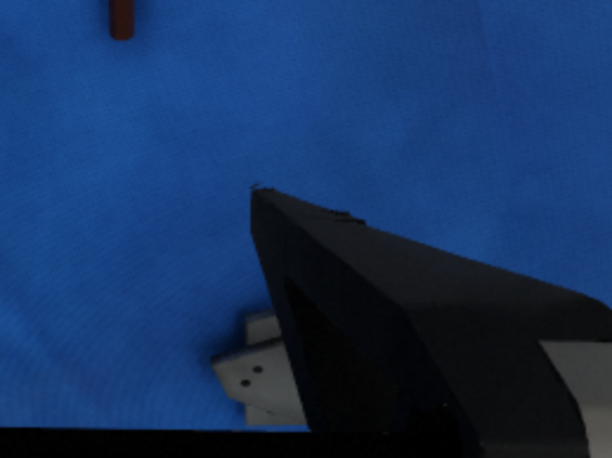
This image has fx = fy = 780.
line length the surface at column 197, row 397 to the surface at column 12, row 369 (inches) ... 3.1
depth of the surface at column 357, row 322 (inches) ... 4.3
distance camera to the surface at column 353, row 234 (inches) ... 5.1
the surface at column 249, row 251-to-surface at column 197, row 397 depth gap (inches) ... 1.8
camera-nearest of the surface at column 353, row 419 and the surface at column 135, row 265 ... surface at column 353, row 419
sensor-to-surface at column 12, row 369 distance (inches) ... 12.0
